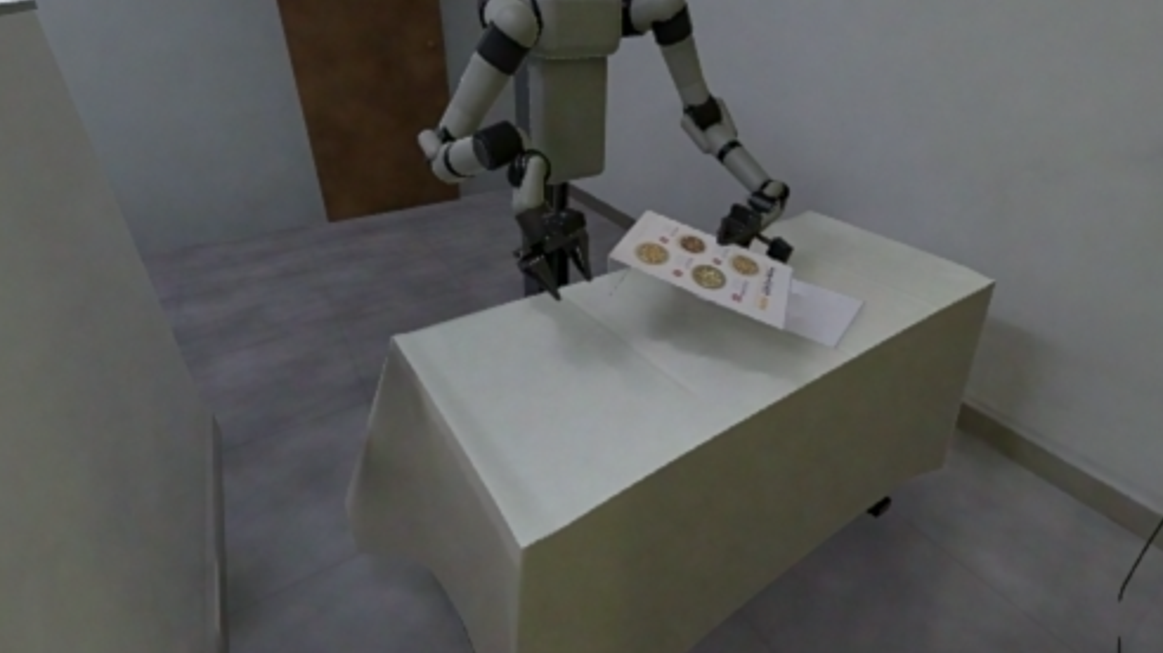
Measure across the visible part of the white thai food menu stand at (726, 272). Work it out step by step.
True span ≈ 31.6 cm
Edge pixels: (614, 249), (791, 286)
Span in the image = √((791 - 614)² + (286 - 249)²) = 181 px
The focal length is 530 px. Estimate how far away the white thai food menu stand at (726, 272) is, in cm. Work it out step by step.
Depth = focal length × true span / span in the image = 530 × 31.6 / 181 = 92.5 cm
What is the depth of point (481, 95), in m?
0.992
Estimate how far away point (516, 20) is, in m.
0.932
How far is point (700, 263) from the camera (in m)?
0.912
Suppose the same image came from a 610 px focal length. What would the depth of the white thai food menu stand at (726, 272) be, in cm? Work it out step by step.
Depth = focal length × true span / span in the image = 610 × 31.6 / 181 = 106.5 cm
